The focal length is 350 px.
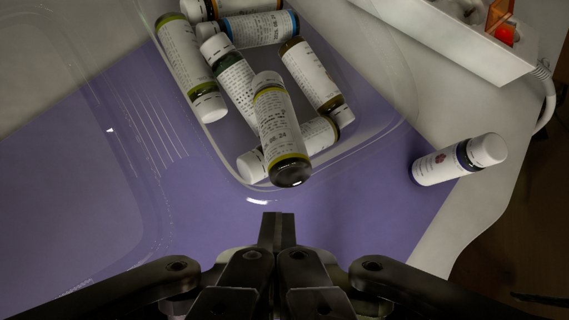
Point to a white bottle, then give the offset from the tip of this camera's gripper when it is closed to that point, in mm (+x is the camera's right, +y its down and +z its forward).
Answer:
(283, 146), offset (2, -37, 45)

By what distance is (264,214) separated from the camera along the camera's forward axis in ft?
0.438

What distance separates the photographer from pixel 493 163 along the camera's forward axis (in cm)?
22.8

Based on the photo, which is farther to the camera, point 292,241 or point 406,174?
point 406,174

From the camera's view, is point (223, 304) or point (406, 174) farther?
point (406, 174)

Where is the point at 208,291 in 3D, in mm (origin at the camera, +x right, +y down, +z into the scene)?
(-15, 26, 70)

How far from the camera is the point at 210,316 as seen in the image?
0.062m

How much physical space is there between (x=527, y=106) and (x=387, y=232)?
222 millimetres

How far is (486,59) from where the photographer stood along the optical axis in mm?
332

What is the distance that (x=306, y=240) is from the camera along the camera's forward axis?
257 mm

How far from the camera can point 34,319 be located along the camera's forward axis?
0.223 feet

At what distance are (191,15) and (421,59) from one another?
0.708ft

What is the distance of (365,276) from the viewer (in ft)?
0.275

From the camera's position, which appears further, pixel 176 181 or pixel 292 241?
pixel 176 181

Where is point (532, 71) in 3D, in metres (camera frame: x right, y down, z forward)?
(0.242, -0.086, 0.345)

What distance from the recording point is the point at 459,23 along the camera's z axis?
30.9 centimetres

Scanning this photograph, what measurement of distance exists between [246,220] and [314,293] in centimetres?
18.2

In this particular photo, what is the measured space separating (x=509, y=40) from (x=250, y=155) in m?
0.267
